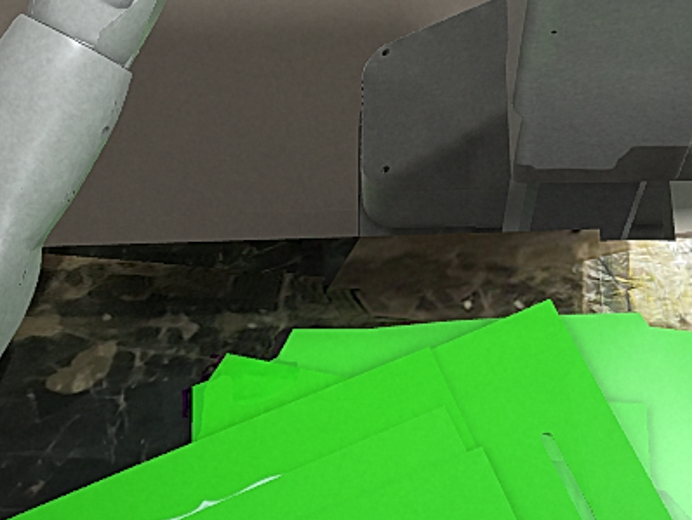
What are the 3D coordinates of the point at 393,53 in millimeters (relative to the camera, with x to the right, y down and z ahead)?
(63, -274, 1672)

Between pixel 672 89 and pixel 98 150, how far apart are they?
0.507 metres

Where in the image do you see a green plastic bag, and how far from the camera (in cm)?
(139,496), 99.4 cm

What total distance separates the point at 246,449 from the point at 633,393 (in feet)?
1.037

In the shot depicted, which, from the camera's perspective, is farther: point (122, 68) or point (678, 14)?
point (678, 14)

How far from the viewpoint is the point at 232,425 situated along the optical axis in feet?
3.346

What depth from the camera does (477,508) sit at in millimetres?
963

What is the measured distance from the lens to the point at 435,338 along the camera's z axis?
1.043m

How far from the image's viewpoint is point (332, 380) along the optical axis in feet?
3.377

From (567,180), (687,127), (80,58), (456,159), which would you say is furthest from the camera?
(456,159)

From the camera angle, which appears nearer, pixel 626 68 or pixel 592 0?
pixel 592 0

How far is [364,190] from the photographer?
1.665m

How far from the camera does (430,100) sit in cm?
160.1

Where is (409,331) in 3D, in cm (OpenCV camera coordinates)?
(5.3, 6.0, 104.8)

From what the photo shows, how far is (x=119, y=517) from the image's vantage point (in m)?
0.989

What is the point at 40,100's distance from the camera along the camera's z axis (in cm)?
90.3

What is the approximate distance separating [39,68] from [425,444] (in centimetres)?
41.4

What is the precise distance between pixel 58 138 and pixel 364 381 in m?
0.315
